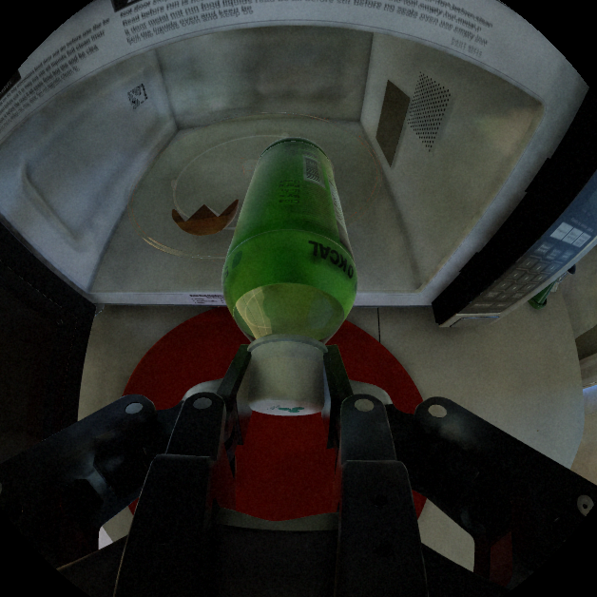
Q1. Report the depth value at the white bottle cap @ (288, 392). Reply in plain English.
A1. 7.5 centimeters.

Q2. Of pixel (128, 376) and pixel (321, 378), which is a longer way from the camera? Reply in plain English.
A2. It would be pixel (128, 376).

Q3. depth from camera for the green bottle @ (306, 267)
Reply in plain English.
A3. 9.1 centimeters or so.

Q4. Distance of pixel (450, 318) from the lens? Reply in plain English.
A4. Depth: 22.7 centimeters.

Q5. Is pixel (481, 263) nearer the camera than pixel (266, 347) is? (yes/no)
A5. no

Q6. Pixel (373, 304) — depth? Reply in plain English.
A6. Approximately 26.5 centimeters.

